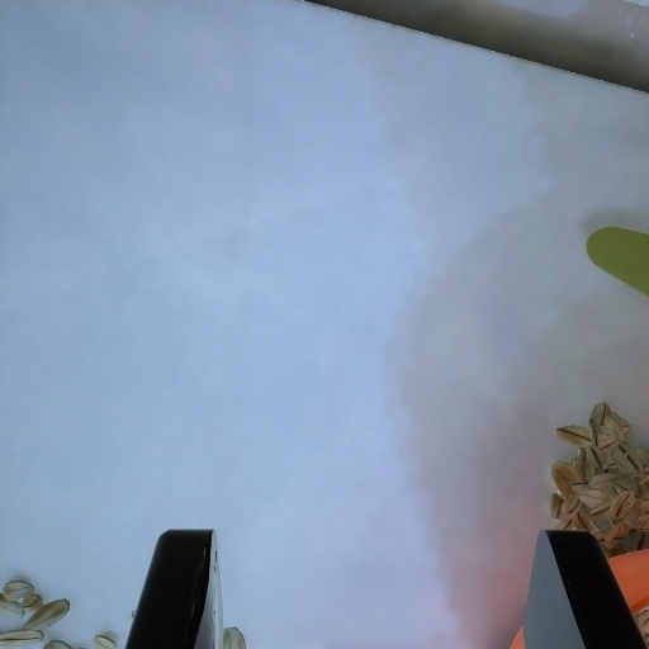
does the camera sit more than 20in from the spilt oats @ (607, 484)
no
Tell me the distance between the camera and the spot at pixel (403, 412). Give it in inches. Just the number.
8.6
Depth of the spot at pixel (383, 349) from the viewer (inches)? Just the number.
8.6
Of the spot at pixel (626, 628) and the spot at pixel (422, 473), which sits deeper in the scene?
spot at pixel (422, 473)
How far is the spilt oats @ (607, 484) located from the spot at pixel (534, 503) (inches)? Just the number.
0.8
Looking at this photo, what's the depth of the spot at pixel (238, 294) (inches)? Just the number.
8.5
